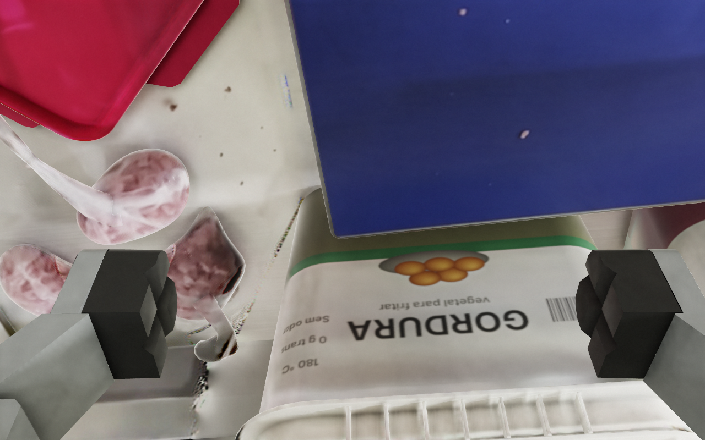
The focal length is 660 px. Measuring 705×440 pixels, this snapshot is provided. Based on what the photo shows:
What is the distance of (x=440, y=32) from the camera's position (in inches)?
14.80

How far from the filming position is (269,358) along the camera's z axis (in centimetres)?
74.1

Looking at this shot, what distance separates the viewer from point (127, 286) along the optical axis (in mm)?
111

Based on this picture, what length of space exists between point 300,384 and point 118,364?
0.322 m

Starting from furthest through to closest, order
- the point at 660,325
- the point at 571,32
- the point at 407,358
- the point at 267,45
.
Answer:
the point at 267,45 → the point at 407,358 → the point at 571,32 → the point at 660,325

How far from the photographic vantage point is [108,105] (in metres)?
0.522

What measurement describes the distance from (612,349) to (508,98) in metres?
0.313

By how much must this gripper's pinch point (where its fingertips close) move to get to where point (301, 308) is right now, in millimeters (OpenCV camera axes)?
(-42, 55, 357)

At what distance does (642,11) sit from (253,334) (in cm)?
52.8

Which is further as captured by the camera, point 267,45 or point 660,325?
point 267,45

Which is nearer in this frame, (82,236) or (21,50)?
(21,50)

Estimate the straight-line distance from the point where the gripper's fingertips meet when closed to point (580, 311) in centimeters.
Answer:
4.0

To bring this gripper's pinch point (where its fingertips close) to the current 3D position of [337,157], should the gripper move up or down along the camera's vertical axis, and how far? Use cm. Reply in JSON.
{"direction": "up", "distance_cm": 5.1}

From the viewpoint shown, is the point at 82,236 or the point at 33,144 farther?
the point at 82,236

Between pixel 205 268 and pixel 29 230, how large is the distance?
0.179 meters

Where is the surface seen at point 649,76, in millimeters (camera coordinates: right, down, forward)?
(179, -86, 397)

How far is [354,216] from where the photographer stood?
469 mm

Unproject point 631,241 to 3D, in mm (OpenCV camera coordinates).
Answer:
(266, 20, 629)

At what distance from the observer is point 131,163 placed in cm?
53.9

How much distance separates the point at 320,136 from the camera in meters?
0.422

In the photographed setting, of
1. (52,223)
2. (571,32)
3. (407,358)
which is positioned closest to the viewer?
(571,32)

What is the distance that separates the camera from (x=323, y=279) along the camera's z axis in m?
0.500

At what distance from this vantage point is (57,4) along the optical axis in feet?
1.529

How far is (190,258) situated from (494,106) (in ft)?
1.082

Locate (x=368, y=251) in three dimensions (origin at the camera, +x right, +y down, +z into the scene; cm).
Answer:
(1.2, 2.5, 52.0)

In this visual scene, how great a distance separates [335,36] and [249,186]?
252 mm

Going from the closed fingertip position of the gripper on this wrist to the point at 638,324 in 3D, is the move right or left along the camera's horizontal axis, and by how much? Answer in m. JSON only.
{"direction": "right", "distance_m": 0.042}
